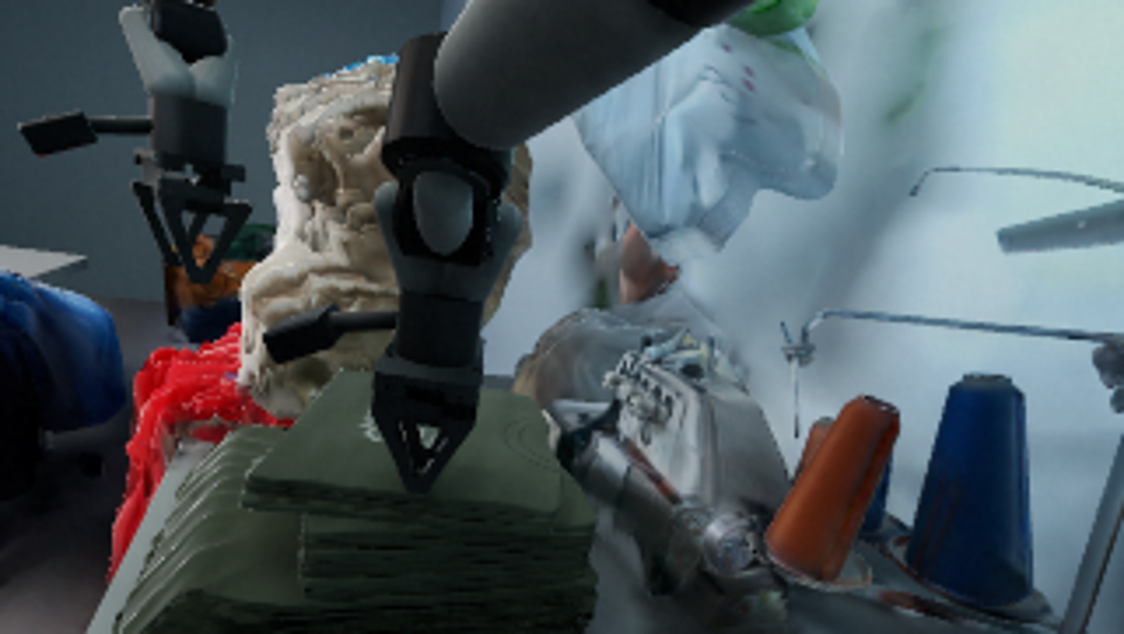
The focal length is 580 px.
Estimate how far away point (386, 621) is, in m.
0.457
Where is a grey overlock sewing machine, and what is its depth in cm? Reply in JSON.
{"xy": [684, 453], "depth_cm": 61.6}
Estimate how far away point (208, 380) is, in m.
0.905
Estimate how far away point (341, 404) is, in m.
0.578
